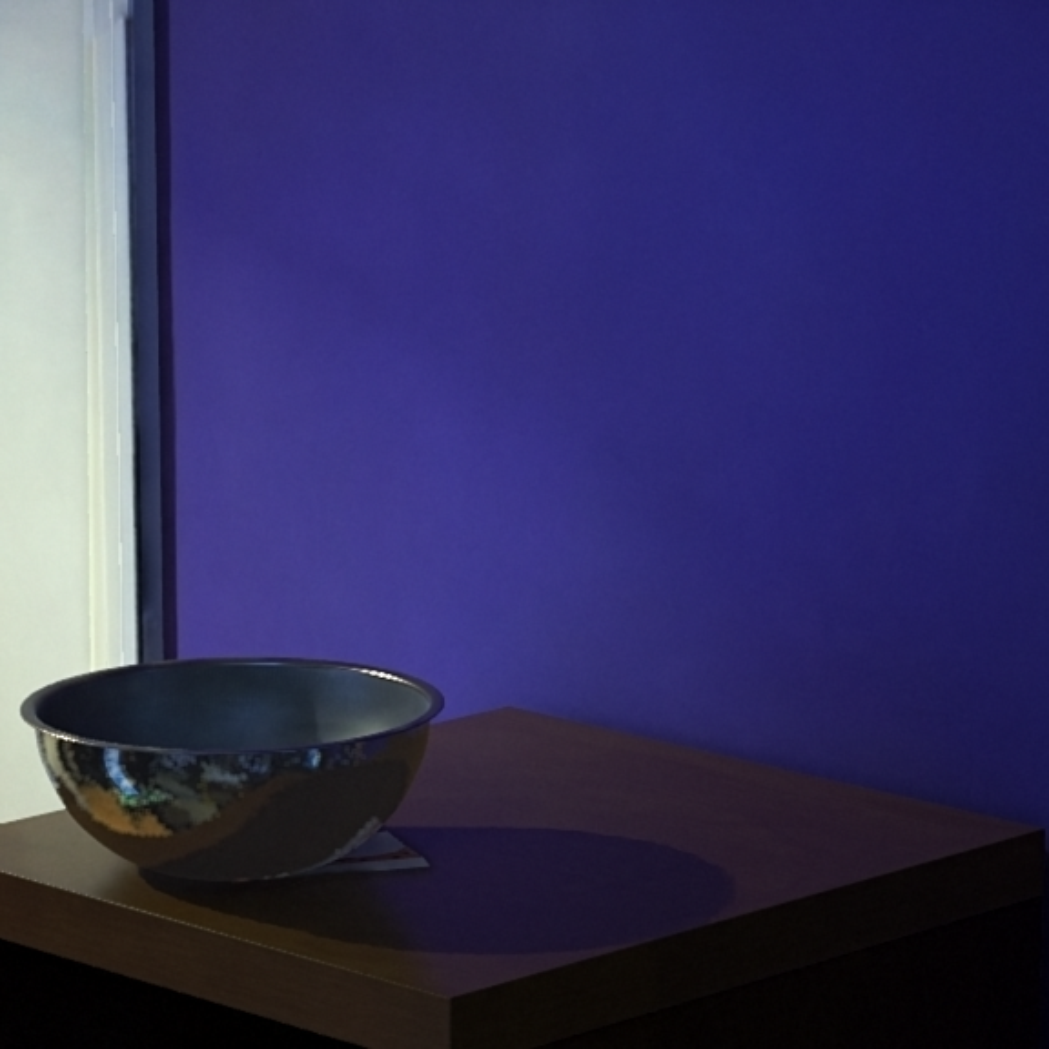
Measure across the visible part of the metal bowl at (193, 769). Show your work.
True size ~ 17.0 cm
Edges: (45, 769), (418, 769)
Size in the image = 418 - 45 = 373 px
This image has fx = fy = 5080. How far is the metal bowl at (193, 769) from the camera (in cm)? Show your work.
Depth = focal length * true size / size in the image = 5080 * 17.0 / 373 = 231.5 cm
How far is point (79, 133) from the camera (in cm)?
290.6
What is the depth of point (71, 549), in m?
2.962
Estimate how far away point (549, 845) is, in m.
2.419
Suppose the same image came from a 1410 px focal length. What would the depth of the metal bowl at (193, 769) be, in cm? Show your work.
Depth = focal length * true size / size in the image = 1410 * 17.0 / 373 = 64.3 cm
